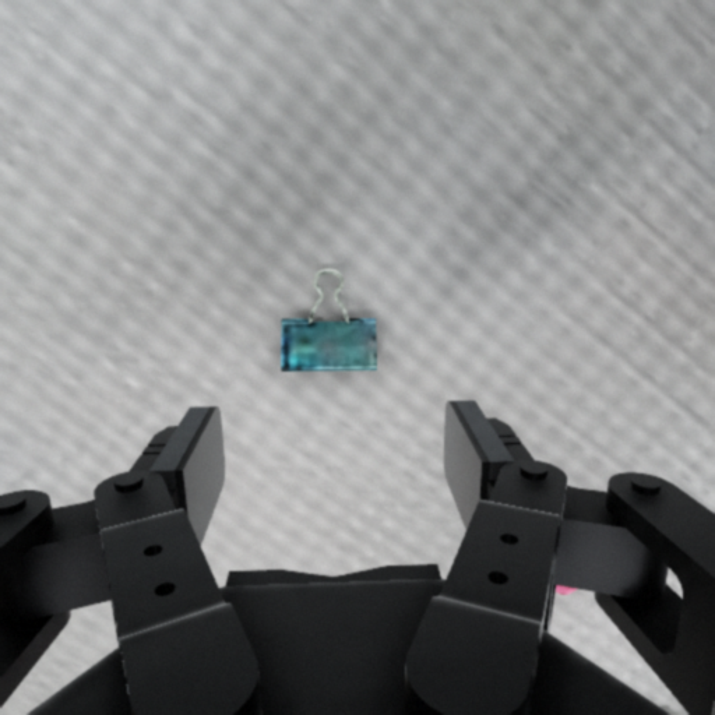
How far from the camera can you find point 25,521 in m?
0.098

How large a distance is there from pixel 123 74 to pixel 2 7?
1.54 inches

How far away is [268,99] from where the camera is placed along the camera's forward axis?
19.3 cm

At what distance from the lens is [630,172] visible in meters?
0.205

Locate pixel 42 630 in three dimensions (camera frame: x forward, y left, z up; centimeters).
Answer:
(10.1, 5.4, -4.7)

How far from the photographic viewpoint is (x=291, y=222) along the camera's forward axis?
0.205 m

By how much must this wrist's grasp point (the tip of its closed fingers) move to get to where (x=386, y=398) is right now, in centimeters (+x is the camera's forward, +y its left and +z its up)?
(7.3, -1.7, 0.6)

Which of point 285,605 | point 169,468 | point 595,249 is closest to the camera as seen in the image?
point 285,605

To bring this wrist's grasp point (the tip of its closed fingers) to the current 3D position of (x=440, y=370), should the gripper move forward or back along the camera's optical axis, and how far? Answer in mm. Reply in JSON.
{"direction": "forward", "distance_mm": 71}

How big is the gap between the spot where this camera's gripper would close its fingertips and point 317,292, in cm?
7.5

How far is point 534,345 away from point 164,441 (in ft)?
0.465

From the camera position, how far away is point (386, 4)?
0.612 ft

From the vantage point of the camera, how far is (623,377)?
22.8cm

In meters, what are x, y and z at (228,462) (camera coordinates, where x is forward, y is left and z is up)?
(0.232, 0.050, -0.041)

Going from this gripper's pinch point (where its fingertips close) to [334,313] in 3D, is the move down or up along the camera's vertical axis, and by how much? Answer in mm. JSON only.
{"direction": "up", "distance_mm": 38}

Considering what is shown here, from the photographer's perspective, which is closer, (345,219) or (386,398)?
(345,219)

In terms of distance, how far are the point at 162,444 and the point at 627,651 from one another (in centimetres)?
24.1

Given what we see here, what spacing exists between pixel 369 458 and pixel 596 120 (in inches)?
5.72

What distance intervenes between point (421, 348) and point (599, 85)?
0.348 ft

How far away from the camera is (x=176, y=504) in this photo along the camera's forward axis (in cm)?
11.7

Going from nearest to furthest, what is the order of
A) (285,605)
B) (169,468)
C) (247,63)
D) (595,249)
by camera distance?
(285,605) < (169,468) < (247,63) < (595,249)

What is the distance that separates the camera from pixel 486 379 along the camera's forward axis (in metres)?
0.226

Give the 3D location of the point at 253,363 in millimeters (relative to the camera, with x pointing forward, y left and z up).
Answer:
(220, 38, -2)

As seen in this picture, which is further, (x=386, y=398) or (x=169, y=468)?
(x=386, y=398)

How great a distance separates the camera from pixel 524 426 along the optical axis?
9.16 inches

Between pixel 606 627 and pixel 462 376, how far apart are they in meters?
0.139

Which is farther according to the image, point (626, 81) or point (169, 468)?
point (626, 81)
